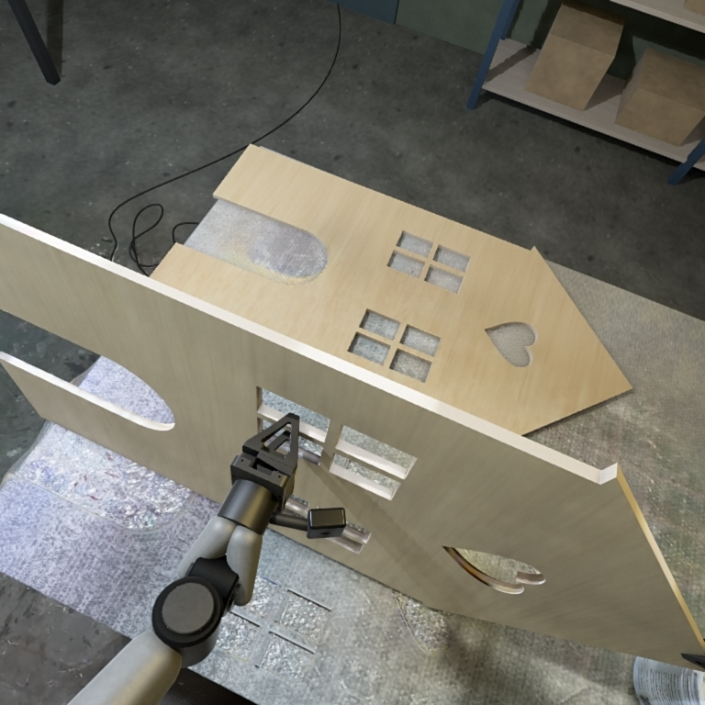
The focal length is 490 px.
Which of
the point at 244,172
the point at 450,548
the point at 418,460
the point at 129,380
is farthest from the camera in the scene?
the point at 244,172

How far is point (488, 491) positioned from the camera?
1.756ft

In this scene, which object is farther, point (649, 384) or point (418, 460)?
point (649, 384)

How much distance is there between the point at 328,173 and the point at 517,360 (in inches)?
29.68

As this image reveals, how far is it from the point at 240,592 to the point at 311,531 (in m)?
0.095

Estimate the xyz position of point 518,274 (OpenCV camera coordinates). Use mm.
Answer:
(454, -212, 1333)

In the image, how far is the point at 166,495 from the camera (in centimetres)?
99.7

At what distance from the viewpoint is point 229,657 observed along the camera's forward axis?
2.904 ft

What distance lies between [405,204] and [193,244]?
60.1cm

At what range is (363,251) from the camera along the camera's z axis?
131.1 centimetres

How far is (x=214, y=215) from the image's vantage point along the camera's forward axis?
1.328m

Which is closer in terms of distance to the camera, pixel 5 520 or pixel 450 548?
pixel 450 548

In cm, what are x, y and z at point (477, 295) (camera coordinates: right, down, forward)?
(33.2, -15.2, 128.9)

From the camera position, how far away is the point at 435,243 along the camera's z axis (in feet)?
4.429

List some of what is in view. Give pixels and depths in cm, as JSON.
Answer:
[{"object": "house shaped plywood panel", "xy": [475, 481], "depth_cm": 53.0}]

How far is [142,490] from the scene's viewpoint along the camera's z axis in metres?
0.996

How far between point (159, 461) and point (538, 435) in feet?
2.738

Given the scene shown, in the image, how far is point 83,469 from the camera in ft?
3.287
